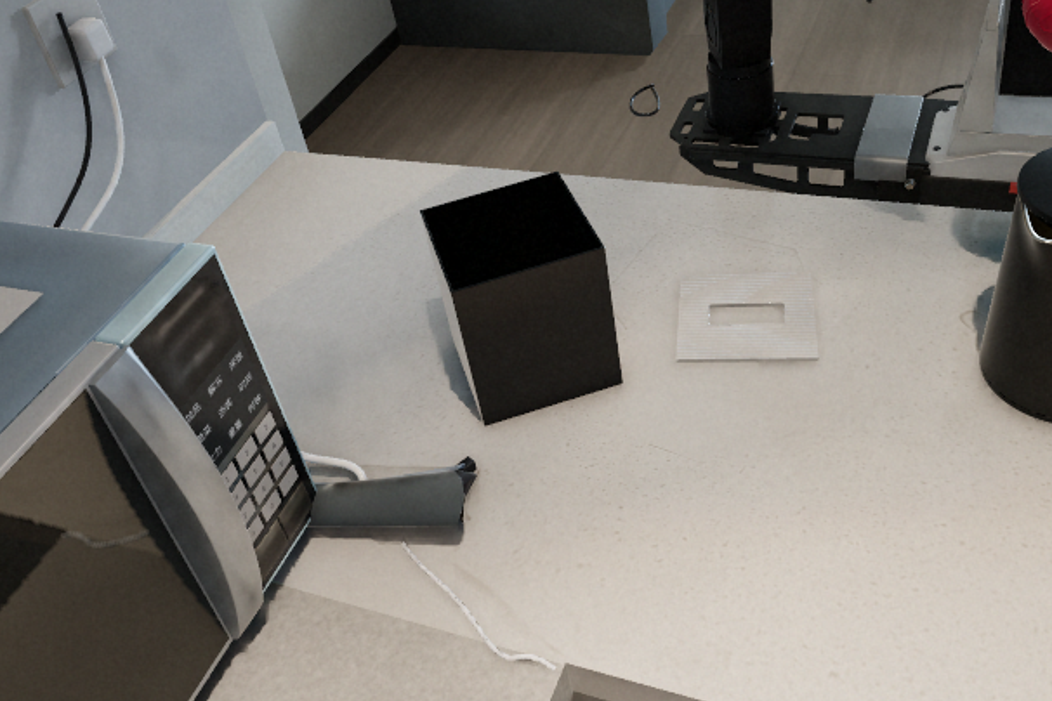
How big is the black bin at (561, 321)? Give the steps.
True size ≈ 19.8 cm
Edges: (498, 187), (560, 402)
Size in pixels = √((560 - 498)² + (402 - 187)²) = 224 px
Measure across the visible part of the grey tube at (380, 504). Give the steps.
True size ≈ 12.6 cm
Edges: (310, 516), (468, 489)
Size in pixels = √((468 - 310)² + (516 - 489)²) = 160 px
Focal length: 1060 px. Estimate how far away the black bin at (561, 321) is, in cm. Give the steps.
Distance = focal length × true size / size in pixels = 1060 × 19.8 / 224 = 93.7 cm
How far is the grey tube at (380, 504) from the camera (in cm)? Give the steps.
Distance = focal length × true size / size in pixels = 1060 × 12.6 / 160 = 83.5 cm
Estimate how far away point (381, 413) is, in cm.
96.6
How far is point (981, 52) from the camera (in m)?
1.105
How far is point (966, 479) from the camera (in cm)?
80.3
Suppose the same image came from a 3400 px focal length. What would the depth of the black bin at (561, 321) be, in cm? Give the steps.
Distance = focal length × true size / size in pixels = 3400 × 19.8 / 224 = 300.5 cm
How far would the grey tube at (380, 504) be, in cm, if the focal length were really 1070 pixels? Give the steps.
Distance = focal length × true size / size in pixels = 1070 × 12.6 / 160 = 84.3 cm
